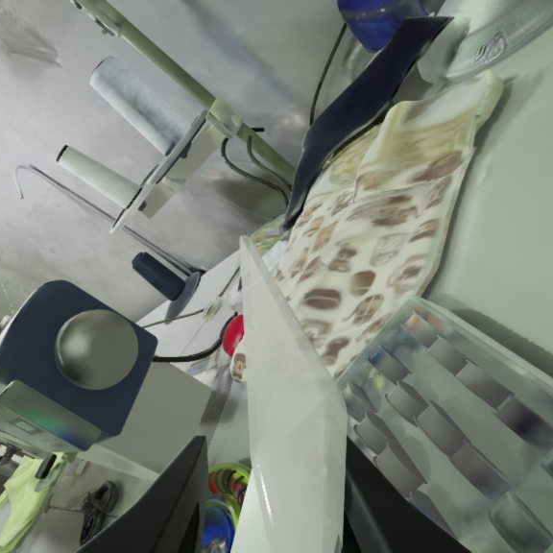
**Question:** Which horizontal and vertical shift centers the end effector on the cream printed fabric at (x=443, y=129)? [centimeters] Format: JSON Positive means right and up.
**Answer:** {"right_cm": 11.3, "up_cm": 5.8}

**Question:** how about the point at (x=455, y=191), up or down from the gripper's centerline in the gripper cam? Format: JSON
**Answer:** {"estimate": "up"}

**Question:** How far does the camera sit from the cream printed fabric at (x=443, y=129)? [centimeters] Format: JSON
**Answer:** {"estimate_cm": 29.4}

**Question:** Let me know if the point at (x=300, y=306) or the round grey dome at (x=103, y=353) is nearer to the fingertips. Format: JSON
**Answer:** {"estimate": "point at (x=300, y=306)"}

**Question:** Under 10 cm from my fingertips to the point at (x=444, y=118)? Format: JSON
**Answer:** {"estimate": false}

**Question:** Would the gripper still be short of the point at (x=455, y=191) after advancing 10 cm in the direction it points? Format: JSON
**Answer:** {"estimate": true}

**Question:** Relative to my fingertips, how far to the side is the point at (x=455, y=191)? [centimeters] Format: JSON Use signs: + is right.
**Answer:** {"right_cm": 10.8}

